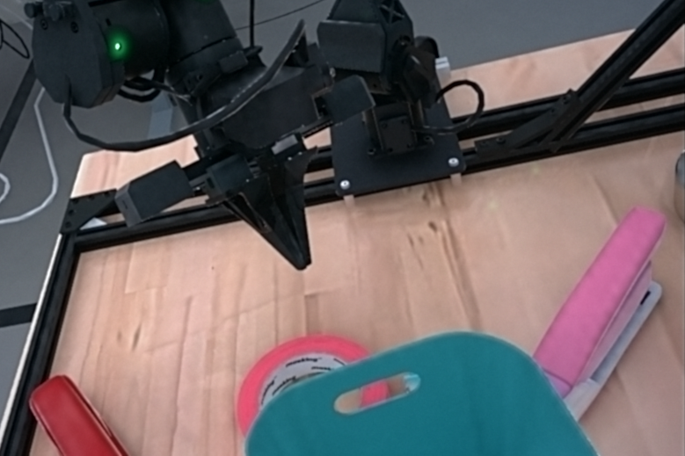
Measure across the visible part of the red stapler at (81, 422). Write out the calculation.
Real size ≈ 4.4 cm
Endpoints: (53, 444), (97, 411)
Size in the image = √((97 - 53)² + (444 - 411)²) = 55 px
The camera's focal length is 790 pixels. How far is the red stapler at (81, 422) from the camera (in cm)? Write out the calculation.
Distance from the camera = focal length · real size / size in the image = 790 · 4.4 / 55 = 63.2 cm
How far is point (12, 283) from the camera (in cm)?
224.5
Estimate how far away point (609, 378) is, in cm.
57.9
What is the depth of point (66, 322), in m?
0.796
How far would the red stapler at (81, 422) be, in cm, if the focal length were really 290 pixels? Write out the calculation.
Distance from the camera = focal length · real size / size in the image = 290 · 4.4 / 55 = 23.2 cm
